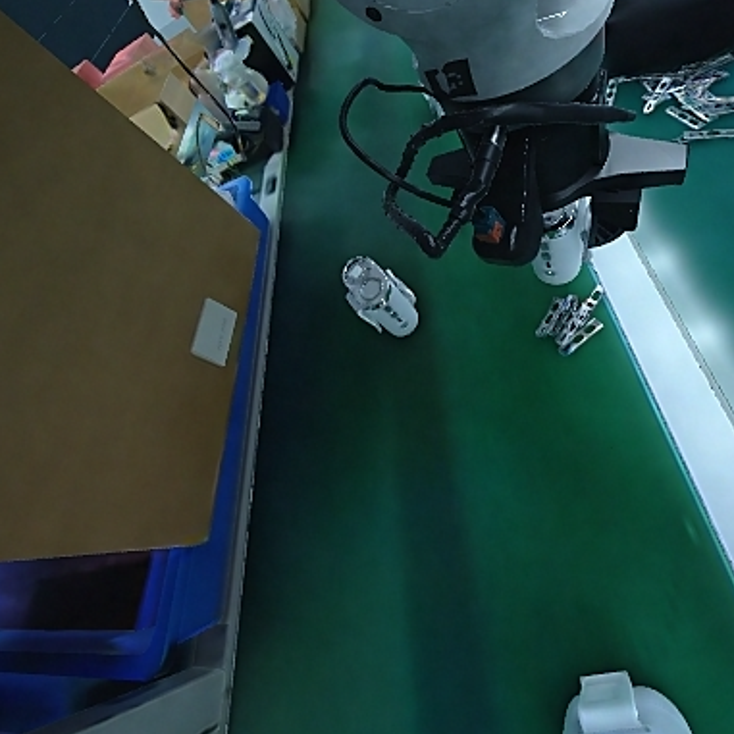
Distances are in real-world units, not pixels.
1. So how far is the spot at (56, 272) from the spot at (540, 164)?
318 mm
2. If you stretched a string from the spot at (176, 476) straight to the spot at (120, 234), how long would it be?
201 mm
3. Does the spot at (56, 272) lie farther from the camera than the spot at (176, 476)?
No
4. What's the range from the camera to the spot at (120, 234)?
305 mm
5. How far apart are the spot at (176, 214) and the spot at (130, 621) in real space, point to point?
349 mm
